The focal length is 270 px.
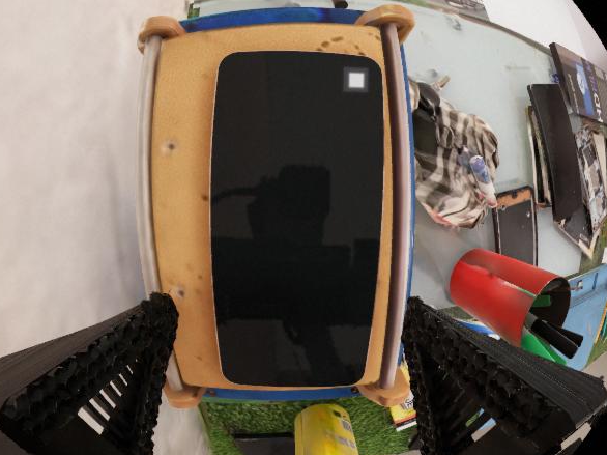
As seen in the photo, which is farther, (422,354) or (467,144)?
(467,144)

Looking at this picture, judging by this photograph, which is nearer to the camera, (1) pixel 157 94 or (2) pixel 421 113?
(1) pixel 157 94

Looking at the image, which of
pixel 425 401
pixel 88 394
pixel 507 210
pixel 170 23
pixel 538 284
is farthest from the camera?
pixel 507 210

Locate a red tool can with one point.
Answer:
(504, 278)

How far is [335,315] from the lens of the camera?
114 millimetres

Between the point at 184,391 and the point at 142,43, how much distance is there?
0.666 ft

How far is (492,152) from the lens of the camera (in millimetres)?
199

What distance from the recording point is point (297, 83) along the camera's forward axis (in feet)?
0.33

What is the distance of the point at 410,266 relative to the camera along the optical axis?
15.1cm

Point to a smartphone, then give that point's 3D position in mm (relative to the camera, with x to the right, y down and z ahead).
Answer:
[284, 279], at (-8, 22, 111)

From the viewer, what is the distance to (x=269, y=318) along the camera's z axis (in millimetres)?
114

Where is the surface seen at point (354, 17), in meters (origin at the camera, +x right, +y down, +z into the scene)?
(0.032, -0.132, 0.130)

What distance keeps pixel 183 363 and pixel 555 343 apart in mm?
253

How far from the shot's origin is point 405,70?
13.6 centimetres

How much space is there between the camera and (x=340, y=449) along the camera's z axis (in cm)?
19.3

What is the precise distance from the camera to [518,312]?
0.14 m

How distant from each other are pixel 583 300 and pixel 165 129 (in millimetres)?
580

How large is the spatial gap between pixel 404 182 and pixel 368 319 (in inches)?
2.56

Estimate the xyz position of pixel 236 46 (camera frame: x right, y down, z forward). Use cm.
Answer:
(-3.2, -8.7, 10.5)
